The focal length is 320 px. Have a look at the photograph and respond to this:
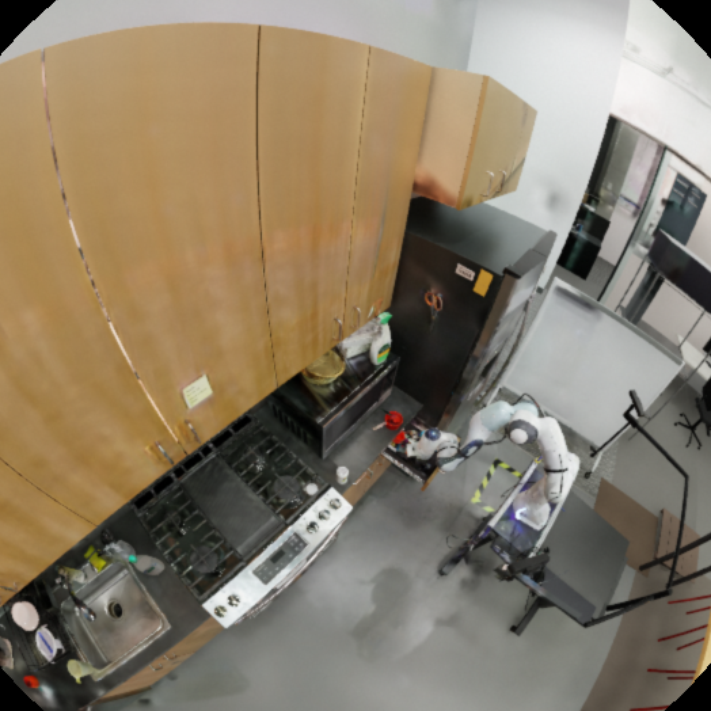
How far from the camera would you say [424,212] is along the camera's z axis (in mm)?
1452

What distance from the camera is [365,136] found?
0.765 m

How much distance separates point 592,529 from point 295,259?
190.4cm

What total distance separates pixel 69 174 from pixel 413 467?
1.669 meters

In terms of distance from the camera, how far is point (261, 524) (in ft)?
3.680

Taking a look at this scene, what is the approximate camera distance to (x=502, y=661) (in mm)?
1286

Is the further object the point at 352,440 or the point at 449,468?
the point at 352,440

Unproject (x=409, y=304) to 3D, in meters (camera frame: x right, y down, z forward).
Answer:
(0.246, -0.233, 1.452)

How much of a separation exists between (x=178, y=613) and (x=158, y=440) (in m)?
0.827

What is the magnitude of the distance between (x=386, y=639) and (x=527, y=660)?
105.5 centimetres

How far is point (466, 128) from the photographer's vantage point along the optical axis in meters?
0.846

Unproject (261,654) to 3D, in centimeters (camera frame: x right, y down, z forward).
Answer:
(-57.4, 181.9, 129.9)

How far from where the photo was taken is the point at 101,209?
14.93 inches

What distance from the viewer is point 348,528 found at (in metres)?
1.992

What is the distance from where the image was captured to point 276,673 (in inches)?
47.97

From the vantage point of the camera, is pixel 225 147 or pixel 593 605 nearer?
pixel 225 147

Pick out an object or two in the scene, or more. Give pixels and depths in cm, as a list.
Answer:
- cabinet door (166,224): 50.0 cm
- stove grate (297,460): 135.5 cm
